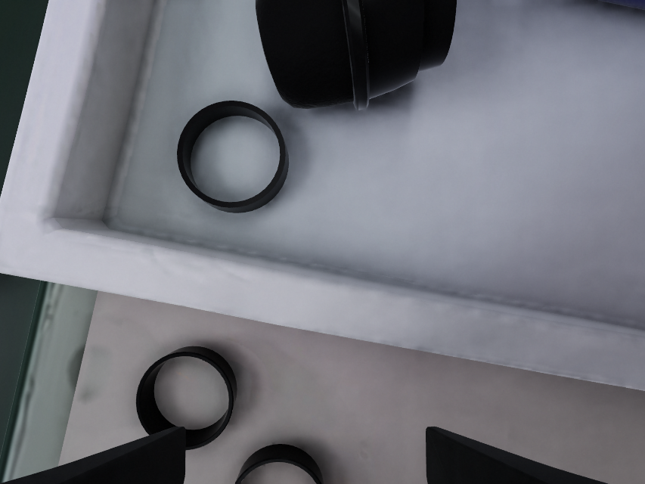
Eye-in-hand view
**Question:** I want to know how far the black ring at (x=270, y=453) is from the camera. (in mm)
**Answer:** Approximately 130 millimeters.

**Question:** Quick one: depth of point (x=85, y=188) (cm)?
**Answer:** Point (x=85, y=188) sits about 10.1 centimeters away.

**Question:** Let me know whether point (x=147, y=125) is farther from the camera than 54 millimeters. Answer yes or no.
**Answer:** yes

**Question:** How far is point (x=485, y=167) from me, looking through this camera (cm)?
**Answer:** I'd say 12.6 centimeters.

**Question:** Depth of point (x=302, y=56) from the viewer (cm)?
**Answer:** I'd say 8.7 centimeters.

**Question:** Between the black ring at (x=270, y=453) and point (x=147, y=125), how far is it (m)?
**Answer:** I'd say 0.156 meters.

